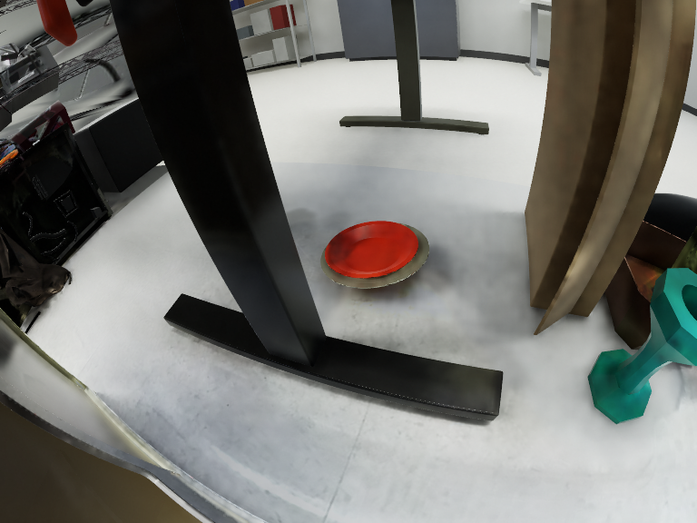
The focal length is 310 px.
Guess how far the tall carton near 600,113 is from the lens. 9.4 in.
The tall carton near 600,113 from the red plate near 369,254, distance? 18.1 in.
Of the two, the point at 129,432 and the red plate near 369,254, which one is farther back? The red plate near 369,254.
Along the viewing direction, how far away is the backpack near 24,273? 23.1 in.
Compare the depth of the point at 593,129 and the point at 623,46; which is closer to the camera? The point at 623,46.
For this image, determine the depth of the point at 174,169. 9.1 in.
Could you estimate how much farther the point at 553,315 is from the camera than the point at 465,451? 2.8 in.
